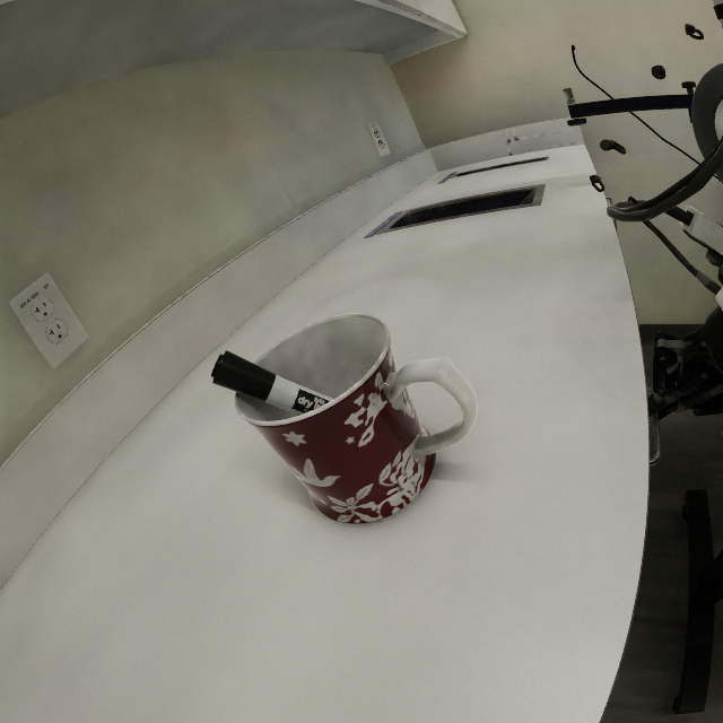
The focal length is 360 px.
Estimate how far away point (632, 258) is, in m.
1.08
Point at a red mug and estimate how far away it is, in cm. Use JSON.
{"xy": [363, 434], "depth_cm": 17.0}
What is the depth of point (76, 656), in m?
0.16
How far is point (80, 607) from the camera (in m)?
0.20
